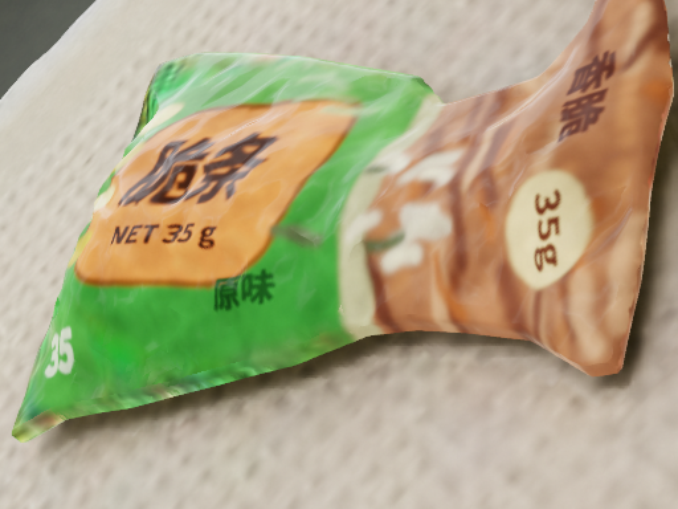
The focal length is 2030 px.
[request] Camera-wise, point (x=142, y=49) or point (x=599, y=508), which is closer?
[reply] point (x=599, y=508)
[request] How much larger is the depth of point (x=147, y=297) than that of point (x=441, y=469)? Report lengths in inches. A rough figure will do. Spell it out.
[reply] three inches
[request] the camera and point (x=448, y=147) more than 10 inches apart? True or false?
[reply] true
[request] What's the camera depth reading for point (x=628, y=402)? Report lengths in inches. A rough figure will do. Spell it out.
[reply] fourteen inches
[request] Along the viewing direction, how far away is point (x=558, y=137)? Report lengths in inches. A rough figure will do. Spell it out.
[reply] sixteen inches
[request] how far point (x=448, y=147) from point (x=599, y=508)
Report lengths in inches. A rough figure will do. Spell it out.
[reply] four inches
